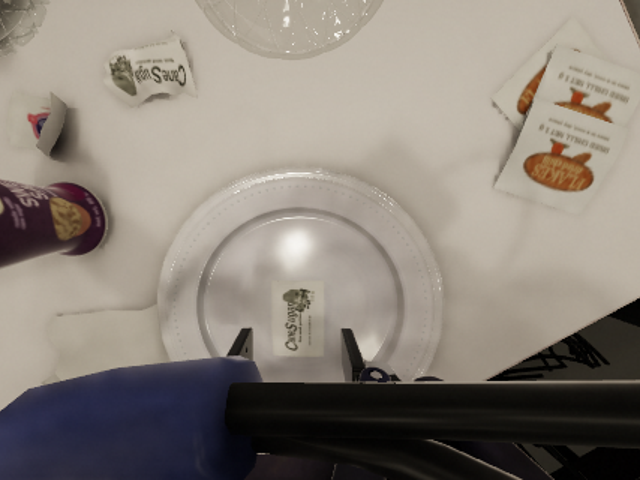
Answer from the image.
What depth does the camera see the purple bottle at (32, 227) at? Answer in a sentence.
The camera is separated from the purple bottle at (32, 227) by 11.0 centimeters.
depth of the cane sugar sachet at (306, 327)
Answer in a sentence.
From the lens, the cane sugar sachet at (306, 327) is about 16.7 centimeters away.
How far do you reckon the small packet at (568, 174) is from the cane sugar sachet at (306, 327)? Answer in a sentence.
Between the small packet at (568, 174) and the cane sugar sachet at (306, 327), the distance is 19.5 centimeters.
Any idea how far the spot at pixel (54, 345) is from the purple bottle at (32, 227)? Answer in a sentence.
The real-world distance between the spot at pixel (54, 345) and the purple bottle at (32, 227) is approximately 11.4 centimeters.
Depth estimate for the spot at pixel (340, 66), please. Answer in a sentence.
The distance between the camera and the spot at pixel (340, 66) comes out to 15.1 centimeters.
